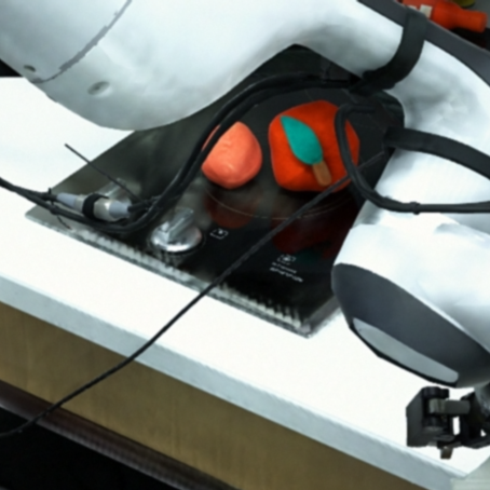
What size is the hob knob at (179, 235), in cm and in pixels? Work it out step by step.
True size: about 3.0 cm
Endpoints: (168, 220), (189, 249)
Size in the image = sqrt((189 - 168)^2 + (249 - 220)^2) = 36 px
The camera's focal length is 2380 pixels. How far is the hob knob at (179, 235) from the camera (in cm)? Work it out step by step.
Distance from the camera = focal length * true size / size in the image = 2380 * 3.0 / 36 = 198.3 cm
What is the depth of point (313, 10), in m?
1.292
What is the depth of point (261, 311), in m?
1.910
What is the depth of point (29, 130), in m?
2.155
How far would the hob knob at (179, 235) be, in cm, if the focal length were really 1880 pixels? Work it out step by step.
Distance from the camera = focal length * true size / size in the image = 1880 * 3.0 / 36 = 156.7 cm
